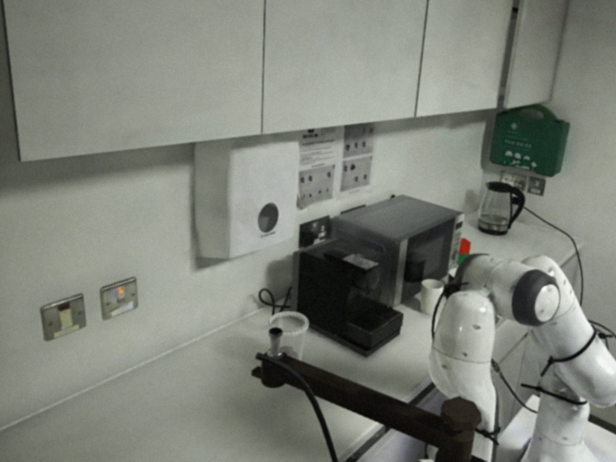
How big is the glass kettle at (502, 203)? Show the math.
Actual span ≈ 23.2 cm
Opposite edges: (496, 230), (507, 183)
Span in pixels = √((507 - 496)² + (230 - 183)²) = 48 px
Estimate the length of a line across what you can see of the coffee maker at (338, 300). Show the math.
Actual span ≈ 26.0 cm
Opposite edges: (297, 308), (381, 292)
Span in pixels = √((381 - 297)² + (308 - 292)²) = 86 px
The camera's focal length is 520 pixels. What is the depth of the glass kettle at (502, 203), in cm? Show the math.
Distance = focal length × actual span / span in pixels = 520 × 23.2 / 48 = 251.3 cm
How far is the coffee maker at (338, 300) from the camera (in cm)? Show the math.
Distance = focal length × actual span / span in pixels = 520 × 26.0 / 86 = 157.2 cm
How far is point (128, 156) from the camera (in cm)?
118.3
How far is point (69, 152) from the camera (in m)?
0.81
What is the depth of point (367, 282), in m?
1.45
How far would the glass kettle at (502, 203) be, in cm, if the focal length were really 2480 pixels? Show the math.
Distance = focal length × actual span / span in pixels = 2480 × 23.2 / 48 = 1198.7 cm
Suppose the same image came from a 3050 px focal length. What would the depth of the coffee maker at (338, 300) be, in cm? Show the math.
Distance = focal length × actual span / span in pixels = 3050 × 26.0 / 86 = 922.1 cm
